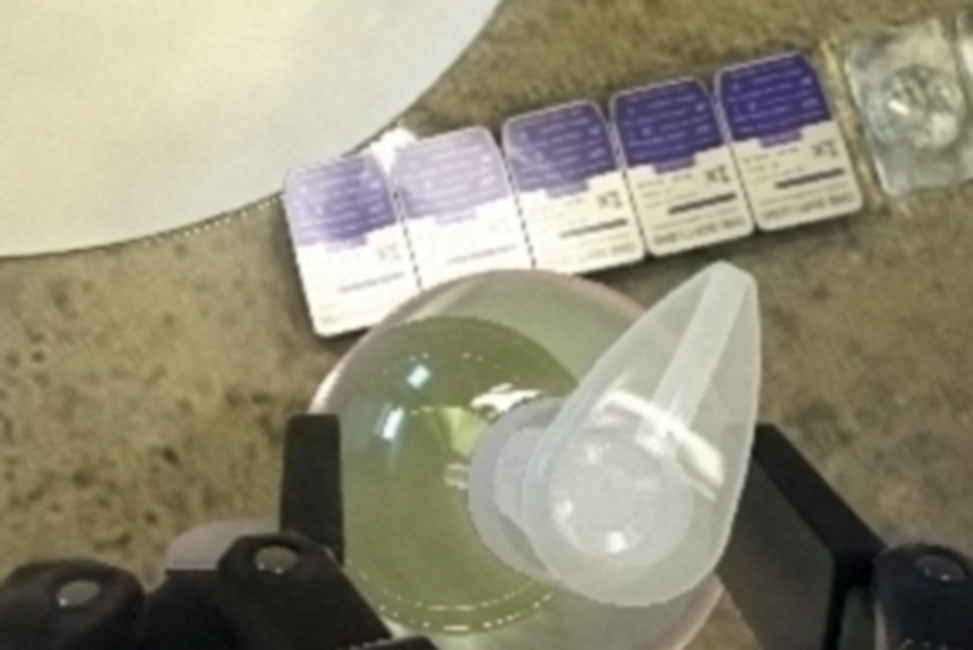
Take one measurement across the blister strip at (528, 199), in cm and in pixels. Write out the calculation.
True span: about 14.7 cm
Edges: (296, 255), (837, 127)
Span in the image = sqrt((837 - 296)^2 + (255 - 127)^2) = 556 px
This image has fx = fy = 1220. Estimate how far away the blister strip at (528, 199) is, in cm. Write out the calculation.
Depth = focal length * true span / span in the image = 1220 * 14.7 / 556 = 32.3 cm
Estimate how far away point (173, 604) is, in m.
0.122
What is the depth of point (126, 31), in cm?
46.7
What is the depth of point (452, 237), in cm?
31.5
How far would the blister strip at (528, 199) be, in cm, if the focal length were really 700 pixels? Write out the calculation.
Depth = focal length * true span / span in the image = 700 * 14.7 / 556 = 18.5 cm
